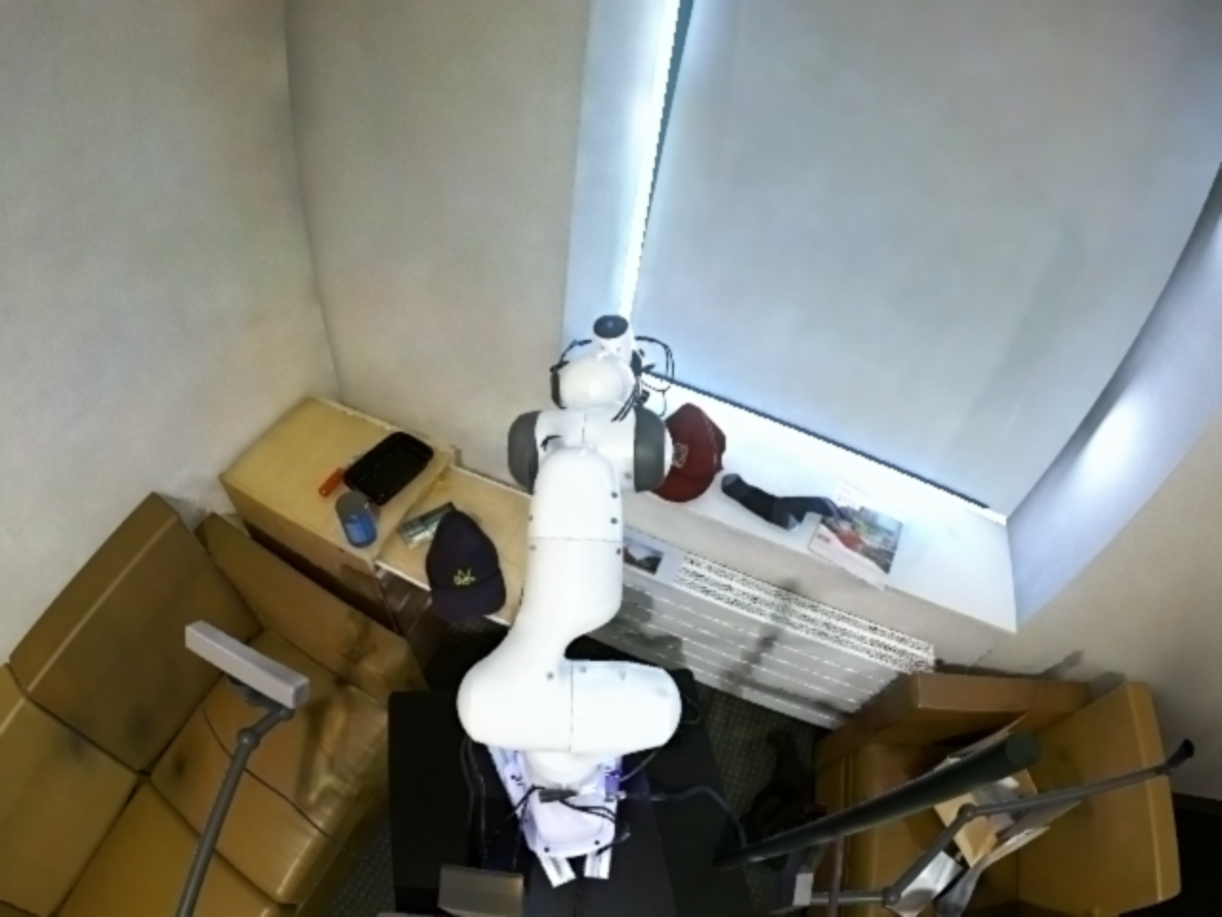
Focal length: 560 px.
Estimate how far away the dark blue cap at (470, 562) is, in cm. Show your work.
Physical size ≈ 17.0 cm
Opposite edges: (425, 573), (498, 556)
Size in pixels = √((498 - 425)² + (573 - 556)²) = 75 px
Depth = focal length · physical size / size in pixels = 560 · 17.0 / 75 = 126.9 cm
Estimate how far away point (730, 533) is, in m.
1.341
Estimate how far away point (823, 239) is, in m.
1.144
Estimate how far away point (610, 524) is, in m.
0.600
